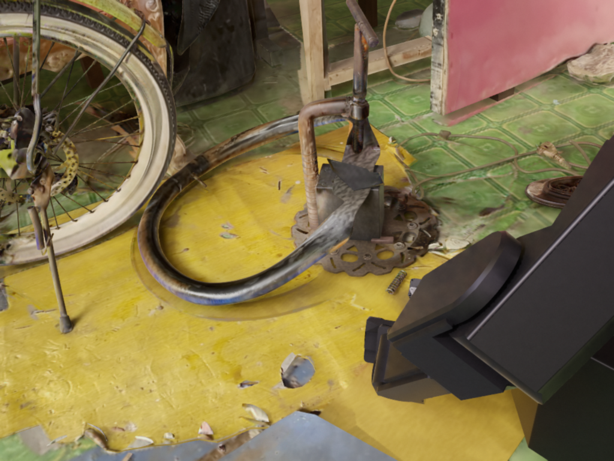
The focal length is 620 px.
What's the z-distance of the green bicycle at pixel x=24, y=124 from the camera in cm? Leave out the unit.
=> 96.9
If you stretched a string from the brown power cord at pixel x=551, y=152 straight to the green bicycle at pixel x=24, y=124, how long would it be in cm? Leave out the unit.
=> 102.2
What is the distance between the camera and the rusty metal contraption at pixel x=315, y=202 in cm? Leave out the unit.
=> 119.0
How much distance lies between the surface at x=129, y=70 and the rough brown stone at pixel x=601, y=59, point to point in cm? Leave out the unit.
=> 119.4
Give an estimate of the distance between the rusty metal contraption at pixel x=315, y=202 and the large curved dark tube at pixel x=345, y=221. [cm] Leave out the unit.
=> 16.4
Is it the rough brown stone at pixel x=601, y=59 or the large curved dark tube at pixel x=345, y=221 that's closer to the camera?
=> large curved dark tube
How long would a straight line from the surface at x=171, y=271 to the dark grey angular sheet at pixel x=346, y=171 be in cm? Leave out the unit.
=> 36.1
